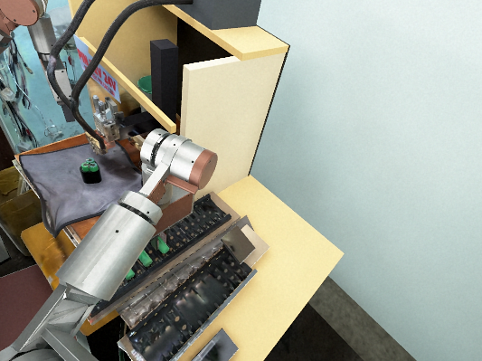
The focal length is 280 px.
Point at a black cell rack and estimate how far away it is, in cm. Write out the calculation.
Pixel: (170, 321)
Endpoints: (180, 283), (215, 318)
Apparent size = √((215 − 180)² + (318 − 283)²) = 49 px
Real size ≈ 11.0 cm
Distance = focal length × real size / apparent size = 280 × 11.0 / 49 = 62.9 cm
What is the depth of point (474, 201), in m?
0.947
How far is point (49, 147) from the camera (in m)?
0.840
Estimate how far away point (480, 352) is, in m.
1.157
